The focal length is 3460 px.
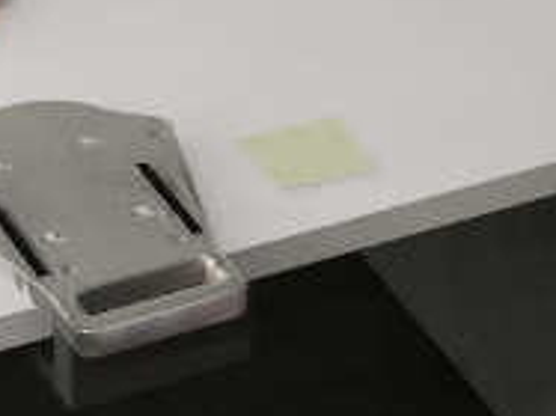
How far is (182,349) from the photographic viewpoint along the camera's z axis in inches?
90.67

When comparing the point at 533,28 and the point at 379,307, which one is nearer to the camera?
the point at 533,28

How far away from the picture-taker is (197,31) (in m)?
2.575

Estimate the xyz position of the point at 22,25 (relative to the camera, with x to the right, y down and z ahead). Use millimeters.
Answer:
(-191, -137, 2586)

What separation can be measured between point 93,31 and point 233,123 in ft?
0.548

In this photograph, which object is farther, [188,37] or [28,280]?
[188,37]

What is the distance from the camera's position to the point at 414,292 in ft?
11.529

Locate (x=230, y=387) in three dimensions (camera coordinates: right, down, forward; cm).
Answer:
(-4.7, 17.9, 343.7)

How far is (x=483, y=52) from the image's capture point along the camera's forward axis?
254.4cm

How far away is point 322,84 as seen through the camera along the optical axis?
98.82 inches

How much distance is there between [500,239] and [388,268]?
0.304m

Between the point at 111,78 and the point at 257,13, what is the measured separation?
138 millimetres

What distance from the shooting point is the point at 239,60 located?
2539mm

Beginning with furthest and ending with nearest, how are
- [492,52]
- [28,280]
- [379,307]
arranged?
1. [379,307]
2. [492,52]
3. [28,280]

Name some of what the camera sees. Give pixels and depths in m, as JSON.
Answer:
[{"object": "pale yellow note", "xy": [275, 156], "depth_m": 2.428}, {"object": "grey metal plate", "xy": [126, 286], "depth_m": 2.279}]

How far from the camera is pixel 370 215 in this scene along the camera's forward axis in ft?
7.786

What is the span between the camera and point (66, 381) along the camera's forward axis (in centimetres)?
228.2

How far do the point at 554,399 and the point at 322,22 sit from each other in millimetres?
778
